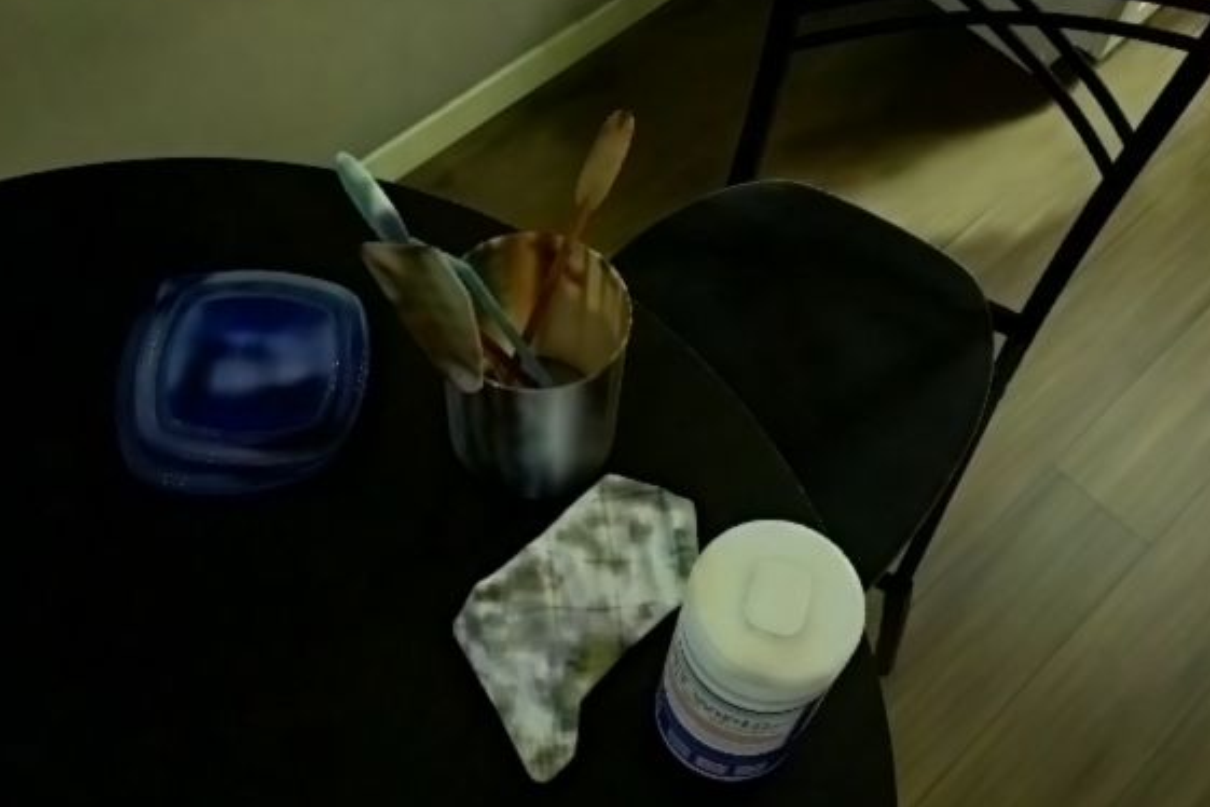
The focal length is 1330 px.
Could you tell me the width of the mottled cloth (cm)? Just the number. 10.9
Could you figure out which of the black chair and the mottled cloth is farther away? black chair
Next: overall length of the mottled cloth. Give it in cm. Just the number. 20.6
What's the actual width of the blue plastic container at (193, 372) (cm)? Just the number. 17.7
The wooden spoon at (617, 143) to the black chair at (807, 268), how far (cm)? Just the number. 59.4
